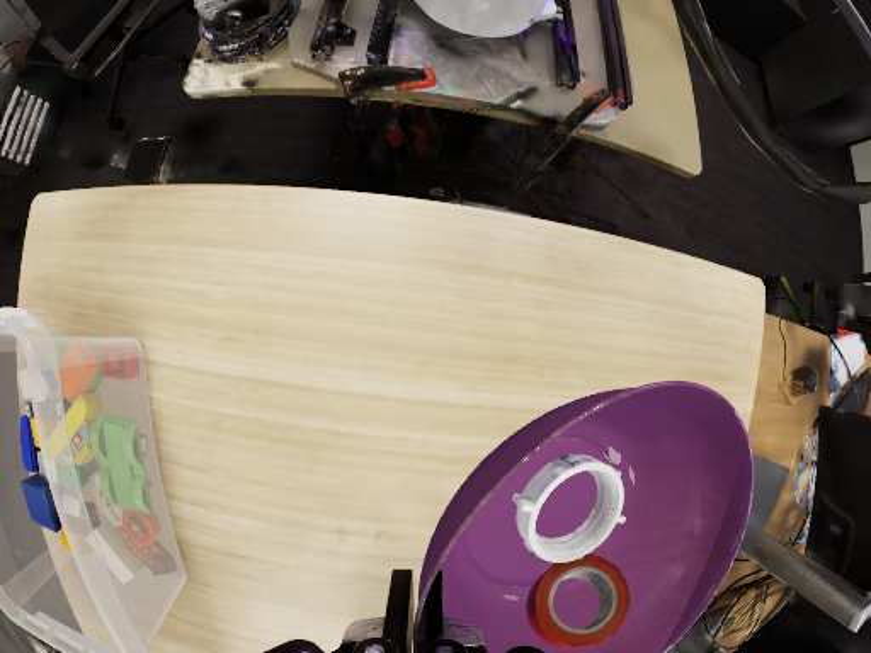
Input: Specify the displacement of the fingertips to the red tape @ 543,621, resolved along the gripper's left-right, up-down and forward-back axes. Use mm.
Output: Right 57 millimeters, down 41 millimeters, forward 18 millimeters
